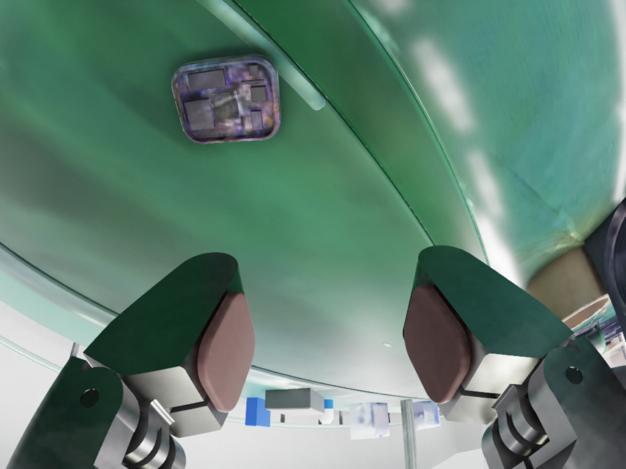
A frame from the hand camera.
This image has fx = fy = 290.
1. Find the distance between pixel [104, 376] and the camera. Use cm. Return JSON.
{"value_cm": 4}
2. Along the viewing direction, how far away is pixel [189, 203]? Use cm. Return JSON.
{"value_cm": 15}
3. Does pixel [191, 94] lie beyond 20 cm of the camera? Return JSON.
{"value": false}
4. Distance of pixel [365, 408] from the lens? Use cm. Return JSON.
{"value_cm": 84}
